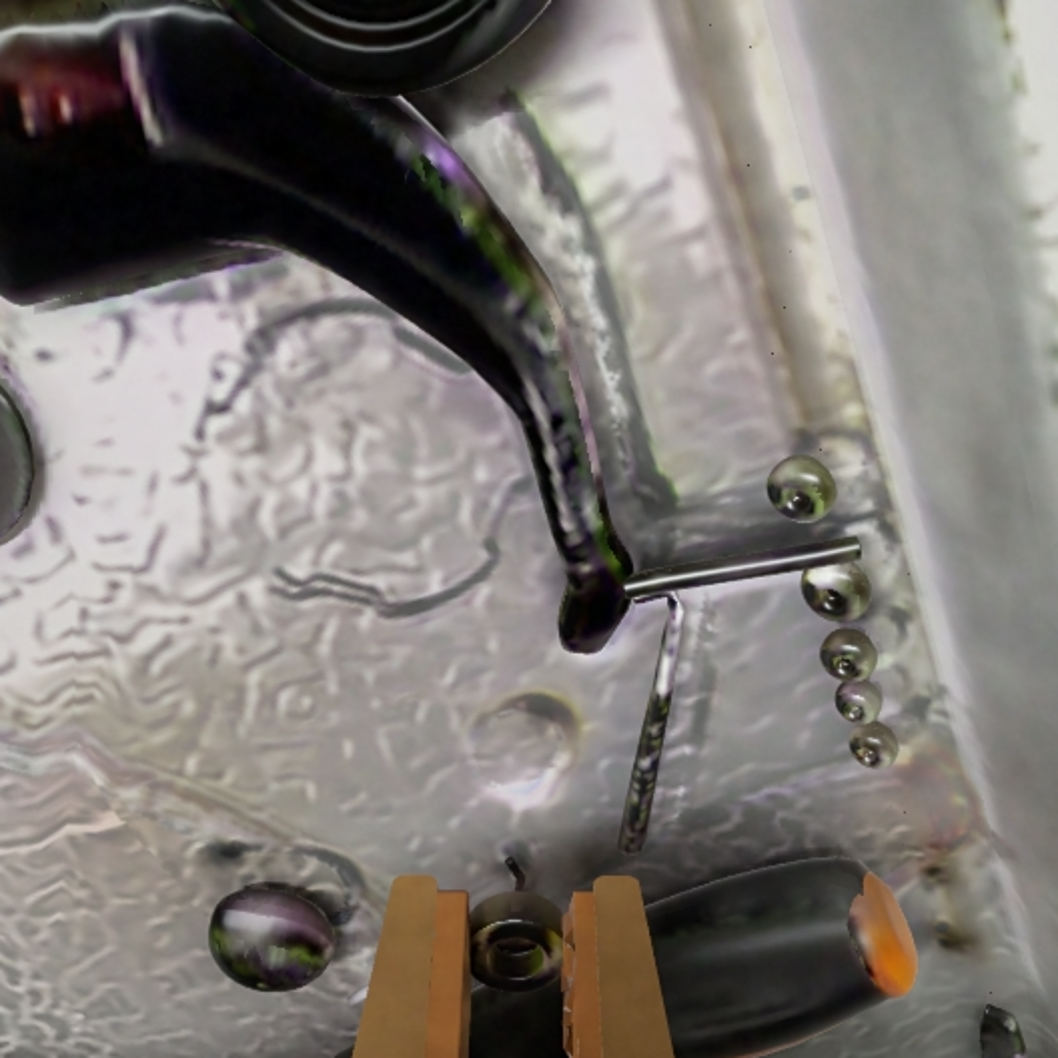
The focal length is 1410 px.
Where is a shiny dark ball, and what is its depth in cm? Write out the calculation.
Location: (263, 928)
Edge pixels: (208, 939), (334, 939)
Span in pixels = 334 - 208 = 126 px
True span ≈ 1.5 cm
Distance from the camera = focal length · true span / span in pixels = 1410 · 1.5 / 126 = 16.8 cm
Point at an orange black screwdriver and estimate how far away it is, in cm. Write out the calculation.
Location: (732, 970)
Edge pixels: (758, 870), (805, 1041)
Span in pixels = √((805 - 758)² + (1041 - 870)²) = 177 px
True span ≈ 2.1 cm
Distance from the camera = focal length · true span / span in pixels = 1410 · 2.1 / 177 = 16.7 cm
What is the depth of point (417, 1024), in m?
0.121
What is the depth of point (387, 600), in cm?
15.1
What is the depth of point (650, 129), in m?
0.123
